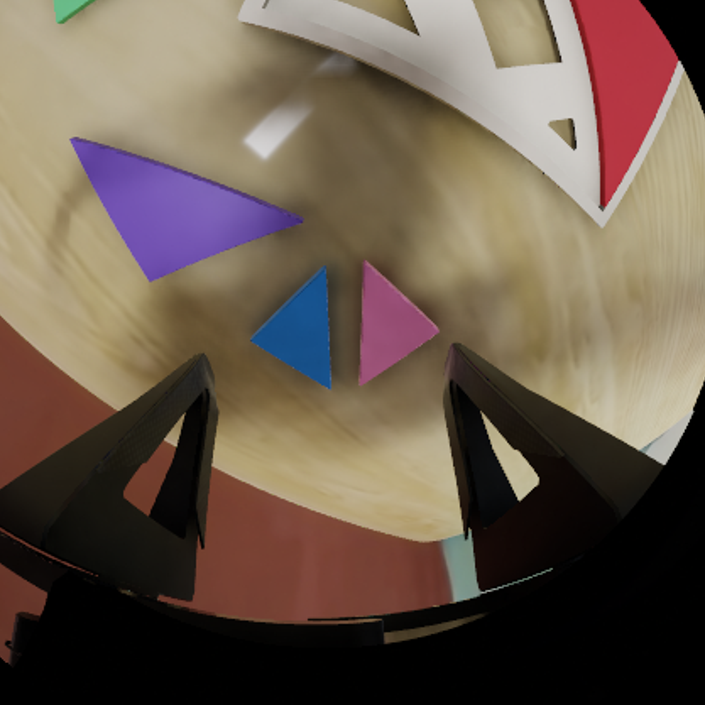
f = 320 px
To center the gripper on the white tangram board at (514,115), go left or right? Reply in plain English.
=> Relative to my fingers, the white tangram board at (514,115) is on my right.
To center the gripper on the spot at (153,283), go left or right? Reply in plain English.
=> Relative to my fingers, the spot at (153,283) is on my left.
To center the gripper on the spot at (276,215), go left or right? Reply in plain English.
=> Relative to my fingers, the spot at (276,215) is on my left.
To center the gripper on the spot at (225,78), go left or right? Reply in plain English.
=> Relative to my fingers, the spot at (225,78) is on my left.
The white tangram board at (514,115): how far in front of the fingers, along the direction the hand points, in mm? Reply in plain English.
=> Moving straight along its axis, the tool tip reaches the level of the white tangram board at (514,115) after 11 millimeters.
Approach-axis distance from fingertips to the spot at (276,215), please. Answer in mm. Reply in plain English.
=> The forward offset of the spot at (276,215) from the gripper's fingertips along the approach axis is 13 millimeters.
